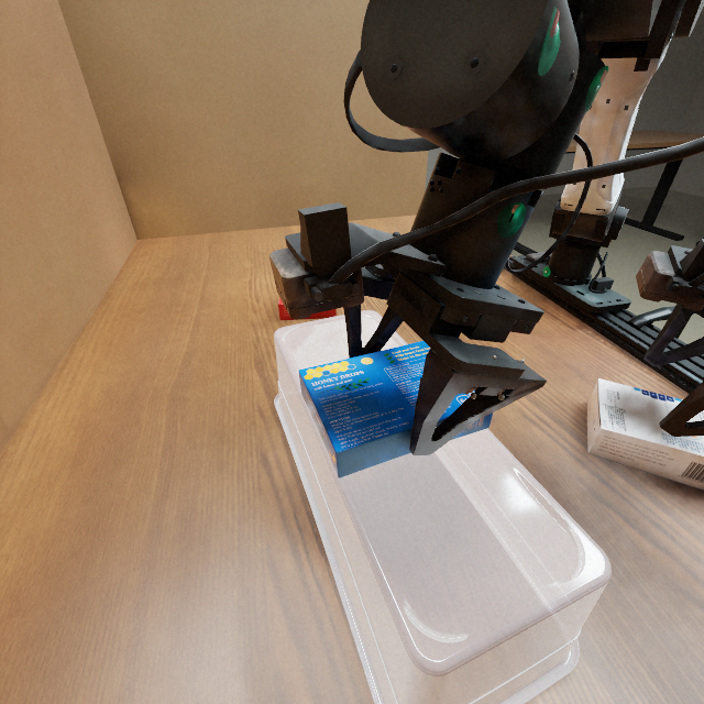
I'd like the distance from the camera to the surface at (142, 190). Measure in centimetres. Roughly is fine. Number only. 86
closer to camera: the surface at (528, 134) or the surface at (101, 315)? surface at (528, 134)
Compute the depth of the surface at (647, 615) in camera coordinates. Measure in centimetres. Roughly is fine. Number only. 25
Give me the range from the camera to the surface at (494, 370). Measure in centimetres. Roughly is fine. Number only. 17
